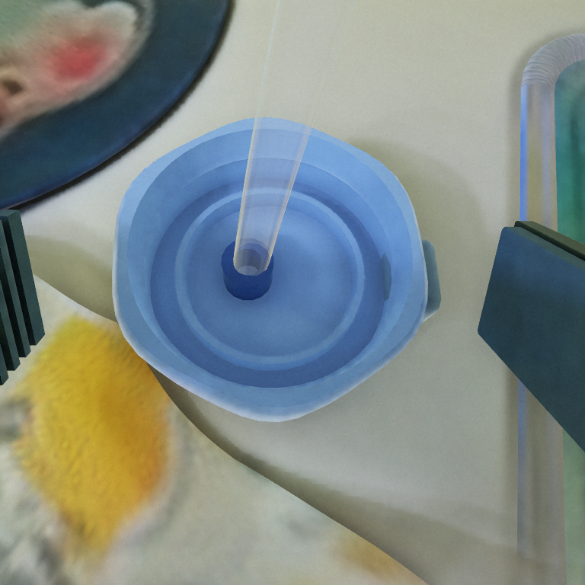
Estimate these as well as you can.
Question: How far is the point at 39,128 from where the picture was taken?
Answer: 13.3 cm

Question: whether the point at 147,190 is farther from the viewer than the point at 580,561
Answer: nope

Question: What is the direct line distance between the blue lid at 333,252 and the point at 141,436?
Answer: 6.0 cm

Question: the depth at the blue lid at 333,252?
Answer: 10.6 cm

